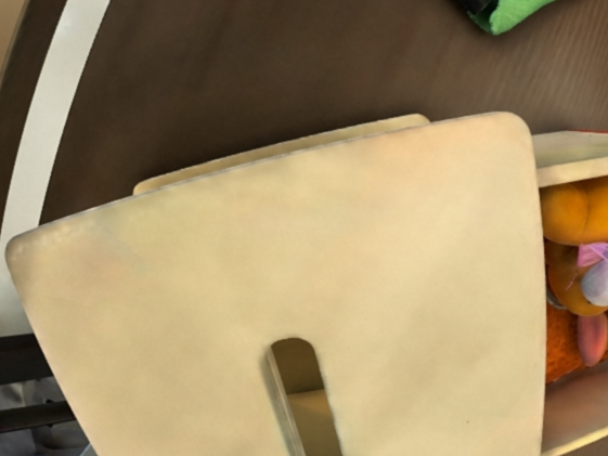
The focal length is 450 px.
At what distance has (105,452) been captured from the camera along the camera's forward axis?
0.13 metres

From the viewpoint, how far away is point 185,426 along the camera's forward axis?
122 mm

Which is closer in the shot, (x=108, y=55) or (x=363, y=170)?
(x=363, y=170)

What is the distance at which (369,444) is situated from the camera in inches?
4.83

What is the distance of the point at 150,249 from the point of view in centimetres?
10.9

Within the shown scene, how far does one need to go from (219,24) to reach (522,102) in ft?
0.51

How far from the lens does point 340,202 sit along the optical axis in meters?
0.11

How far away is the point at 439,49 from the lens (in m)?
0.20

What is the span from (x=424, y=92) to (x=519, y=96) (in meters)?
0.05

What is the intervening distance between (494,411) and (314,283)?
7.0 centimetres

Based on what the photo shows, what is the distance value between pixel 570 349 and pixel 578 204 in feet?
0.24

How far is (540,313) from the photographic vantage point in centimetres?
11.2

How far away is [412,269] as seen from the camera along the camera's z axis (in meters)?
0.11

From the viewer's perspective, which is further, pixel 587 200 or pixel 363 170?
pixel 587 200

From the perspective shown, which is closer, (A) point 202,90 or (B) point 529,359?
(B) point 529,359

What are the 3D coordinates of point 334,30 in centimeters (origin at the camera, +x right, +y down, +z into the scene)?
(1.5, -9.5, 20.0)

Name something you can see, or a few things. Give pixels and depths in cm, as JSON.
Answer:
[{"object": "wooden box", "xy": [412, 243], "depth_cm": 10.8}]

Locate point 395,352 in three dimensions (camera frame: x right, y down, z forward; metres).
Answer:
(0.025, 0.033, 0.115)
